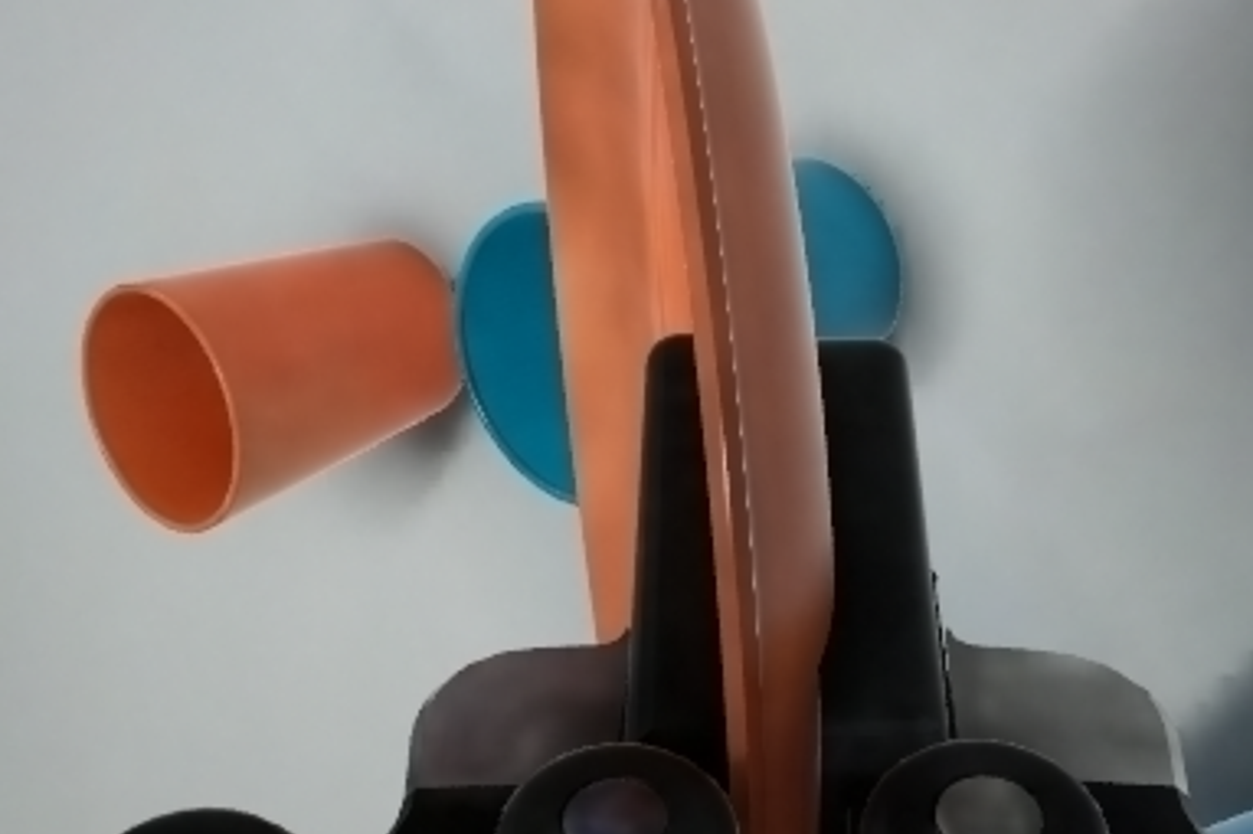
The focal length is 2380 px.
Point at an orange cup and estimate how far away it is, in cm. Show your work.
Pixel: (263, 351)
Edges: (253, 258), (294, 486)
Span in pixels = √((294 − 253)² + (486 − 258)²) = 232 px
Real span ≈ 3.7 cm
Depth = focal length × real span / span in pixels = 2380 × 3.7 / 232 = 38.0 cm
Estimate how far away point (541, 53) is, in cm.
20.1
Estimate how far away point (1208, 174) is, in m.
0.30
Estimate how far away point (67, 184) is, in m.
0.47
